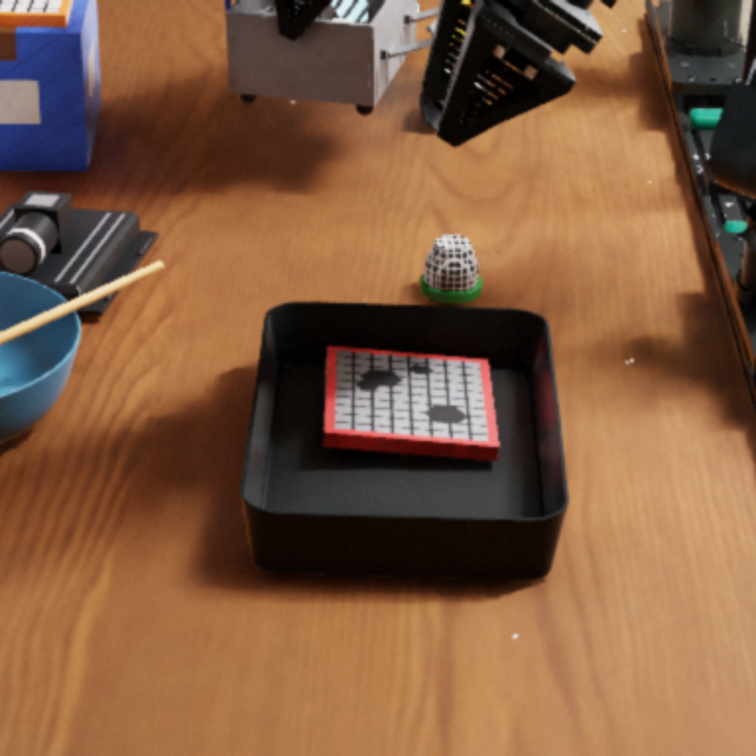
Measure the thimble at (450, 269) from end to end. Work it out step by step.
True size ≈ 4.9 cm
Endpoints: (450, 234), (450, 302)
Size in pixels = 302 − 234 = 68 px
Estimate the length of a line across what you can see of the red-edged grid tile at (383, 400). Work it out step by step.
True size ≈ 10.6 cm
Endpoints: (325, 396), (493, 410)
Size in pixels = √((493 − 325)² + (410 − 396)²) = 169 px
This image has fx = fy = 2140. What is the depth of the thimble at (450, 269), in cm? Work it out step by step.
Distance from the camera = focal length × true size ÷ size in pixels = 2140 × 4.9 ÷ 68 = 154.2 cm
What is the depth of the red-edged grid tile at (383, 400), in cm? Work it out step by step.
Distance from the camera = focal length × true size ÷ size in pixels = 2140 × 10.6 ÷ 169 = 134.2 cm
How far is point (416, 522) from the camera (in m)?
1.18
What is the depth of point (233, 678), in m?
1.12
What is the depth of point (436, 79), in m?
1.25
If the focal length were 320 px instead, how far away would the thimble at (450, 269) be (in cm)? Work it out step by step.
Distance from the camera = focal length × true size ÷ size in pixels = 320 × 4.9 ÷ 68 = 23.1 cm
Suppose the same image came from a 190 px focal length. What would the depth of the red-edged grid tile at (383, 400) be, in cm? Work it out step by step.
Distance from the camera = focal length × true size ÷ size in pixels = 190 × 10.6 ÷ 169 = 11.9 cm
